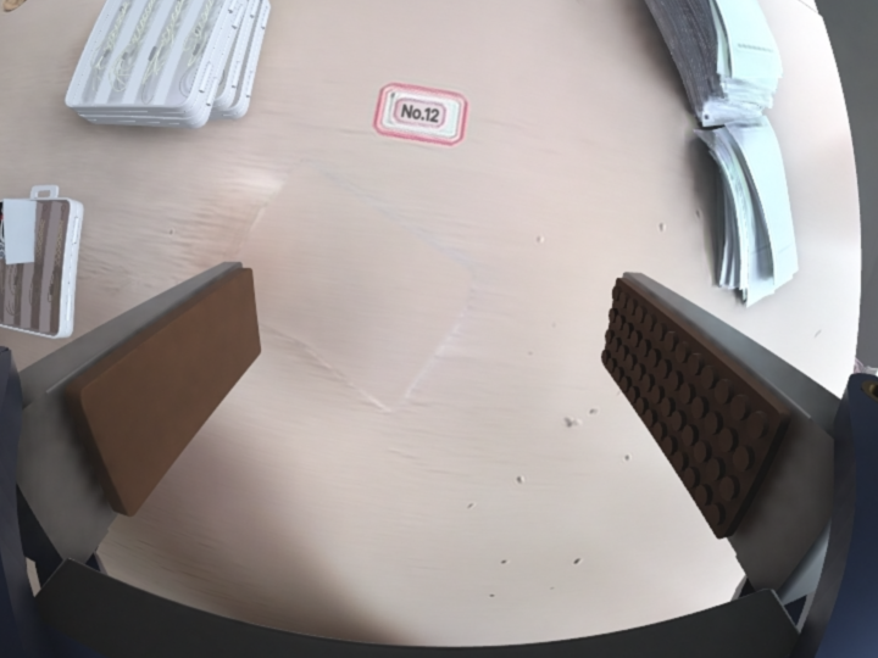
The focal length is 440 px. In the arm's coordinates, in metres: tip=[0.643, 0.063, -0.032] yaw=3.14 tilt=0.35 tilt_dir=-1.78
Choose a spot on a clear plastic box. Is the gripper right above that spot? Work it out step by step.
Clear plastic box: at (122, 70)
Where the gripper would land: (418, 299)
Gap right in the picture ≈ -0.119 m
Gap up in the picture ≈ 0.083 m
Picture right, in the arm's axes = (cos(yaw), sin(yaw)) = (cos(3.14), sin(3.14)) = (-1.000, 0.002)
Picture up, in the arm's axes = (-sin(yaw), cos(yaw)) = (-0.002, -1.000)
Move = gap right * picture right + gap up * picture up = -0.119 * (-1.000, 0.002) + 0.083 * (-0.002, -1.000) = (0.119, -0.083) m
Target = tip + move = (0.643, 0.063) + (0.119, -0.083) = (0.762, -0.020) m
Distance to move = sqrt(0.119^2 + (-0.083)^2) = 0.145 m
Lined up (within 0.02 m)? 0.145 >= 0.02, so no
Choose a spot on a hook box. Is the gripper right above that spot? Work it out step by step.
Hook box: at (240, 44)
Where the gripper would land: (418, 299)
Gap right in the picture ≈ -0.078 m
Gap up in the picture ≈ 0.103 m
Picture right, in the arm's axes = (cos(yaw), sin(yaw)) = (cos(3.14), sin(3.14)) = (-1.000, 0.002)
Picture up, in the arm's axes = (-sin(yaw), cos(yaw)) = (-0.002, -1.000)
Move = gap right * picture right + gap up * picture up = -0.078 * (-1.000, 0.002) + 0.103 * (-0.002, -1.000) = (0.078, -0.103) m
Target = tip + move = (0.643, 0.063) + (0.078, -0.103) = (0.721, -0.040) m
Distance to move = sqrt(0.078^2 + (-0.103)^2) = 0.129 m
Lined up (within 0.02 m)? 0.129 >= 0.02, so no
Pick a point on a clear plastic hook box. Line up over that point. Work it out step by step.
Clear plastic hook box: at (35, 262)
Where the gripper would land: (418, 299)
Gap right in the picture ≈ -0.183 m
Gap up in the picture ≈ 0.009 m
Picture right, in the arm's axes = (cos(yaw), sin(yaw)) = (cos(3.14), sin(3.14)) = (-1.000, 0.002)
Picture up, in the arm's axes = (-sin(yaw), cos(yaw)) = (-0.002, -1.000)
Move = gap right * picture right + gap up * picture up = -0.183 * (-1.000, 0.002) + 0.009 * (-0.002, -1.000) = (0.183, -0.009) m
Target = tip + move = (0.643, 0.063) + (0.183, -0.009) = (0.826, 0.054) m
Distance to move = sqrt(0.183^2 + (-0.009)^2) = 0.183 m
Lined up to begin with (within 0.02 m)? 0.183 >= 0.02, so no
